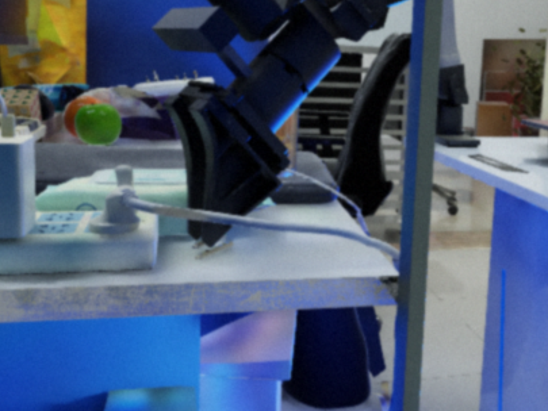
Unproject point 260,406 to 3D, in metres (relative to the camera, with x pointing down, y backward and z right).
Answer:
(0.425, -1.523, -0.021)

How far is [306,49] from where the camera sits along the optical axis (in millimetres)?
588

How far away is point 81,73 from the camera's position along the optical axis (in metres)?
1.525

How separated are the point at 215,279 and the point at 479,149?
33.37 inches

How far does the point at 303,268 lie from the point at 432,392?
56.98 inches

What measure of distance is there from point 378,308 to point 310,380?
0.774 meters

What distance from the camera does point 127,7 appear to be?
5.357 feet

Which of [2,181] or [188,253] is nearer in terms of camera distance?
[2,181]

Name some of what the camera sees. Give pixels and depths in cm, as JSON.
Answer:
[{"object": "white power adapter", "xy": [6, 162], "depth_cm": 53.3}]

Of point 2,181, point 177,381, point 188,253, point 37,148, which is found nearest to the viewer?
point 2,181

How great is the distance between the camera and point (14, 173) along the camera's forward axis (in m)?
0.535

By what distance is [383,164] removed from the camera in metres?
2.214

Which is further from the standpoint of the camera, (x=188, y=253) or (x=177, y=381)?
(x=177, y=381)

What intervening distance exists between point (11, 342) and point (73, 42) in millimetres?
617

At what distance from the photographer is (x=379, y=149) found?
2.165m

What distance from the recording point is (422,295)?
0.531 m

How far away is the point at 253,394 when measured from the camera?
4.984 feet

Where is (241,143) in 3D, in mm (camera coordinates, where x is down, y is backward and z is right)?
(-51, -562, -24)
